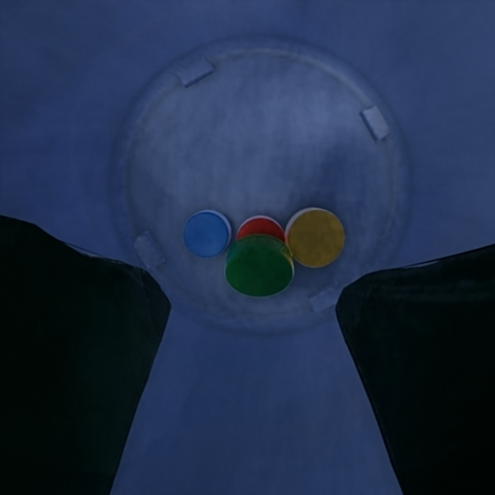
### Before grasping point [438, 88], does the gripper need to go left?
no

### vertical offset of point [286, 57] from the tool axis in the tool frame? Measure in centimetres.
9.1 cm up

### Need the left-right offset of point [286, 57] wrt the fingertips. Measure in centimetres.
2.4 cm right

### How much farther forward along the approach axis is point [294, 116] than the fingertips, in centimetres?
around 11.1 cm

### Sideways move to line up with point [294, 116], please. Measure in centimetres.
2.8 cm right

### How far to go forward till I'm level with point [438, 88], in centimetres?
around 5.3 cm

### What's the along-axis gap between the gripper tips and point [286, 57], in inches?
around 4.9 in

